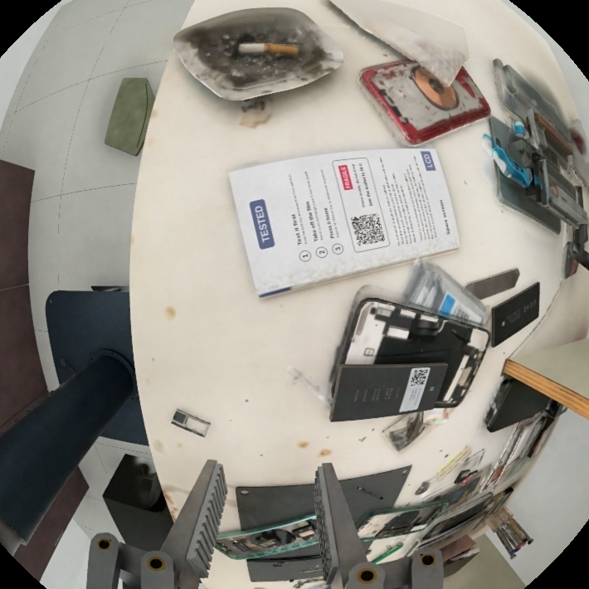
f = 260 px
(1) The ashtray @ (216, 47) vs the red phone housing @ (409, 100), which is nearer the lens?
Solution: ashtray
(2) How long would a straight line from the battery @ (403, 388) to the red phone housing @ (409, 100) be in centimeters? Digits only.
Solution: 23.6
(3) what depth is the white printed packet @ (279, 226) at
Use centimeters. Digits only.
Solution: 15.9
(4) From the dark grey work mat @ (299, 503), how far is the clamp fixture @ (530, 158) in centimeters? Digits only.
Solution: 43.0
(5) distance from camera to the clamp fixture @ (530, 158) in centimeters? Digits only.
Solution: 16.0
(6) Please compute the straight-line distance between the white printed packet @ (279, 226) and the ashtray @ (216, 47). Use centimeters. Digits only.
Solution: 15.8
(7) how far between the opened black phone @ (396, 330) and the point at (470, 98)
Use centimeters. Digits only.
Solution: 25.1
